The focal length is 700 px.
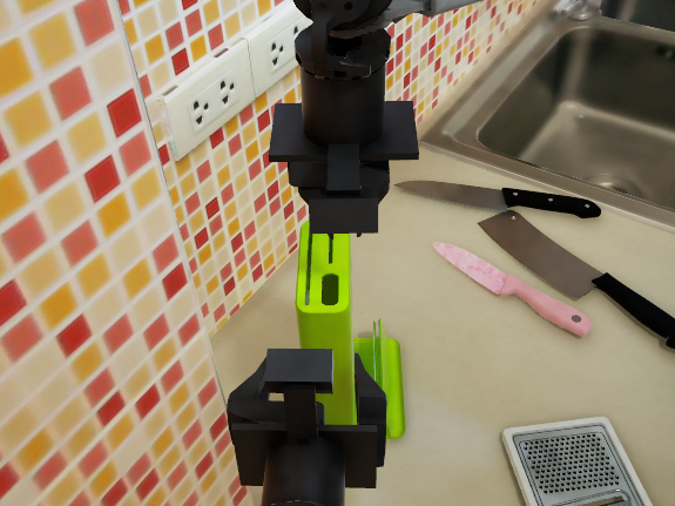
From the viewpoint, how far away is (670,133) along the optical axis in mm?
1374

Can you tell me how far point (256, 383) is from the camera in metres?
0.53

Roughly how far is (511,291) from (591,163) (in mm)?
590

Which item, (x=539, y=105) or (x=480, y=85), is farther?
(x=539, y=105)

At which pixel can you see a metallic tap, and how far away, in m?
[594, 14], 1.351 m

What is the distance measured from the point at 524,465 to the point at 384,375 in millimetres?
165

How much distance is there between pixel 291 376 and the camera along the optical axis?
43.8cm

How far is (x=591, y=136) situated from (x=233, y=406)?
3.676ft

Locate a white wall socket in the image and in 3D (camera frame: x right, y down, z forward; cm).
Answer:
(180, 108), at (-14.4, -13.2, 63.4)

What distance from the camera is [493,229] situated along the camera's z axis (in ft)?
3.14

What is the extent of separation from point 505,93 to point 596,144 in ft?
0.96

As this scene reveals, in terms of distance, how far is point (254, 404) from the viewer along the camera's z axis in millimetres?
504

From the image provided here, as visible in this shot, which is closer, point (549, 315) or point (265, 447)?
point (265, 447)

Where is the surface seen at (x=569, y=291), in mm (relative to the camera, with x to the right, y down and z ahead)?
(282, 47, 868)

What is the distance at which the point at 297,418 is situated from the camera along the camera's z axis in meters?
0.45

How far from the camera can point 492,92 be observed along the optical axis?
1.20 meters

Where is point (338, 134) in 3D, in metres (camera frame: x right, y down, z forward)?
(0.001, -0.079, 0.469)

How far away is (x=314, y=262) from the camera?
2.115ft

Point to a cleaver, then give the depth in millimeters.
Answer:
(552, 262), 906 millimeters

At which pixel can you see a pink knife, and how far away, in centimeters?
(575,318), 82.5 centimeters

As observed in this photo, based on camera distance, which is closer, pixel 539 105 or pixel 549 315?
pixel 549 315
